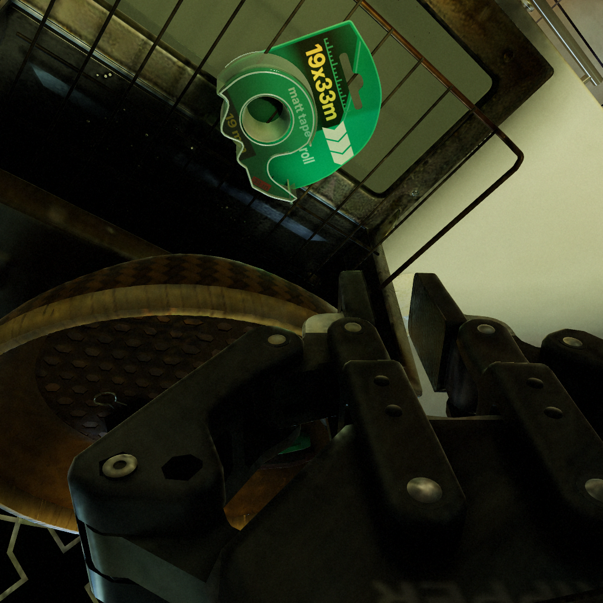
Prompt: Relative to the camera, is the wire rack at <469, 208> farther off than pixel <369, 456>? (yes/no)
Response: yes

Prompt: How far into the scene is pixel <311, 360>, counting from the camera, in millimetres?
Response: 123 millimetres

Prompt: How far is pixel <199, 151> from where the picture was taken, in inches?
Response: 16.9 inches

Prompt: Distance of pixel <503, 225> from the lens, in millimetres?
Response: 612 millimetres

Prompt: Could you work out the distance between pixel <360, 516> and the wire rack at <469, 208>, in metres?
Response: 0.351 metres

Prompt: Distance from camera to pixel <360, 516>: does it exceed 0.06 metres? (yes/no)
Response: yes

